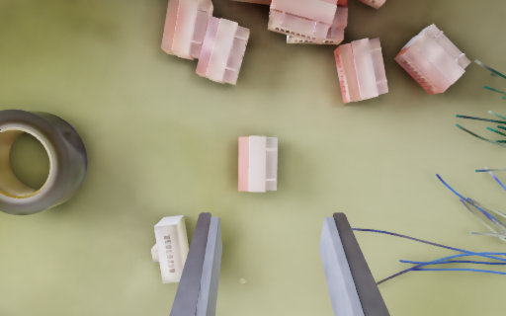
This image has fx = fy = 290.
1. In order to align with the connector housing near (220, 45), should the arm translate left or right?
Left.
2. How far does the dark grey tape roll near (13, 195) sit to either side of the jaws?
Left: 5.5 inches.
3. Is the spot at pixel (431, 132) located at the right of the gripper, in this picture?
Yes.
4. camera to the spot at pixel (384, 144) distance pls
6.8 inches.
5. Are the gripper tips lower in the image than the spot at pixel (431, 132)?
Yes.
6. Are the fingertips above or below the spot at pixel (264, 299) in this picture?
Above.
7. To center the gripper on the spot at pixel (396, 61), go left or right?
Right.
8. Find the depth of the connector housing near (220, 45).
6.1 inches.
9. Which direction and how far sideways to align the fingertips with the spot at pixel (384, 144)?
Right: 2.8 inches.
